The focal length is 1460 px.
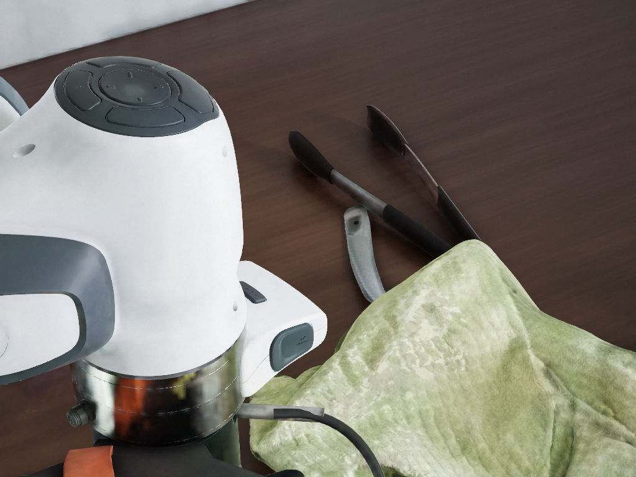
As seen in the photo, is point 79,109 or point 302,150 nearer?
point 79,109

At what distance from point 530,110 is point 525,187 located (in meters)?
0.132

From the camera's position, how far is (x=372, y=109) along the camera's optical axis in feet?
4.564

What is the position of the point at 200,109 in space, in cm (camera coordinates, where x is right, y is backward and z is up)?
(-5.0, -62.8, 5.6)

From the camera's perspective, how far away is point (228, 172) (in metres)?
0.642

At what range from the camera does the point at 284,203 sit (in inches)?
51.85

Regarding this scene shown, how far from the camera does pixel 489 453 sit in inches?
40.14

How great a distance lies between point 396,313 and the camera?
1.067 m

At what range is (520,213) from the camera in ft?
4.238

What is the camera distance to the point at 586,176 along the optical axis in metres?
1.335

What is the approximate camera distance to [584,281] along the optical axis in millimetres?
1213

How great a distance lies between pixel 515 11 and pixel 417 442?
2.347 ft

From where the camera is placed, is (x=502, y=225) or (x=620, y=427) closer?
(x=620, y=427)

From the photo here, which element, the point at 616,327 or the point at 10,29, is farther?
the point at 10,29

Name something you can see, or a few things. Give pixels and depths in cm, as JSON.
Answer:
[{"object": "utensil", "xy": [356, 233], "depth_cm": 127.0}]

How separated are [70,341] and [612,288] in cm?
67.2

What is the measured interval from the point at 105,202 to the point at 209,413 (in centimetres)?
13.5

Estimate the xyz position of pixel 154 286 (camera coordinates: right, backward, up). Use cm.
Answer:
(-7.2, -64.1, -2.1)
